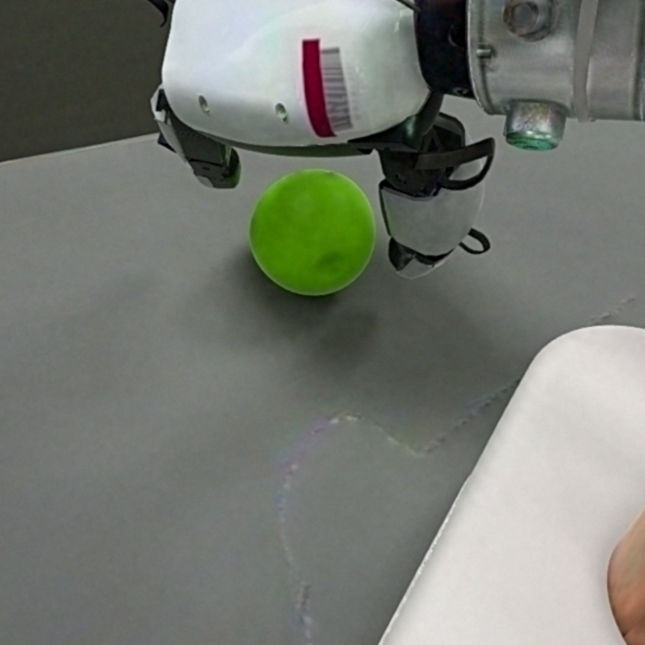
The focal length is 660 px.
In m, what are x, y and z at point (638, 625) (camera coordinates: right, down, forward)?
(0.063, 0.060, 0.131)

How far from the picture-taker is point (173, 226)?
38.3 centimetres

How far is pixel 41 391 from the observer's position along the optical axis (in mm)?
294

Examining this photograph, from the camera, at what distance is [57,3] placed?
0.98 m

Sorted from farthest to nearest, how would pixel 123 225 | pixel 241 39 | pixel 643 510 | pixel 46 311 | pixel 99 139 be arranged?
pixel 99 139 → pixel 123 225 → pixel 46 311 → pixel 241 39 → pixel 643 510

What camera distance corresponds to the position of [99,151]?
0.44 meters

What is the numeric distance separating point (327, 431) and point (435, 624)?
0.489 ft

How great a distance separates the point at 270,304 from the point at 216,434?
0.08 meters

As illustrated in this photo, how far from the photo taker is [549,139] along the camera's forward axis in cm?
17.5

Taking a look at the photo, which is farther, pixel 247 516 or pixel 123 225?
pixel 123 225

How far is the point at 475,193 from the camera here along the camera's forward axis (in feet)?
0.82

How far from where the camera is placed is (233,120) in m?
0.21

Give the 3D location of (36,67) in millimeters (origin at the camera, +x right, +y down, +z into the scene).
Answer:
(-445, -398, 1031)

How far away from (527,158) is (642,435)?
326mm

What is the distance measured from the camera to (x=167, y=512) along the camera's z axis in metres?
0.26

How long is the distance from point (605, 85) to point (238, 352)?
0.671 feet

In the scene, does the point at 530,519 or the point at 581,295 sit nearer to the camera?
the point at 530,519
